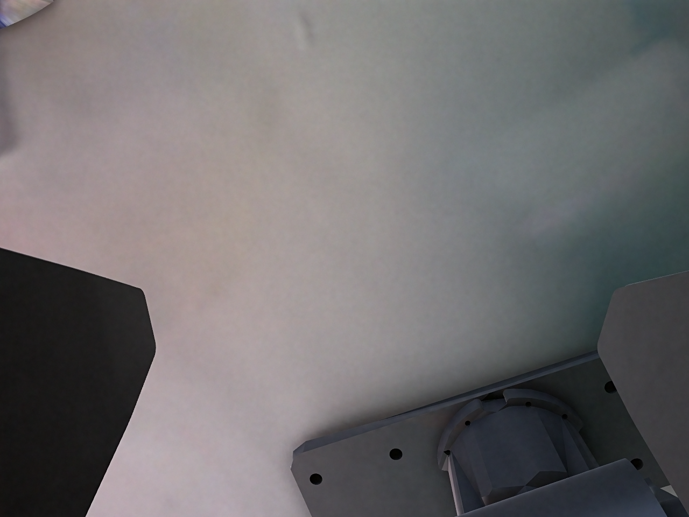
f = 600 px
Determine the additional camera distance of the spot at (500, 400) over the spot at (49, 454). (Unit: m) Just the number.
0.208

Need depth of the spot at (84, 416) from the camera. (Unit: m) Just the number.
0.067

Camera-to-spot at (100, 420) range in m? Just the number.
0.071

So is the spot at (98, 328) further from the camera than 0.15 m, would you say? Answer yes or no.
no

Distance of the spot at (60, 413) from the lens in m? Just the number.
0.062

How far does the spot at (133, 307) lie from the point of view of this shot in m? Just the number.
0.082

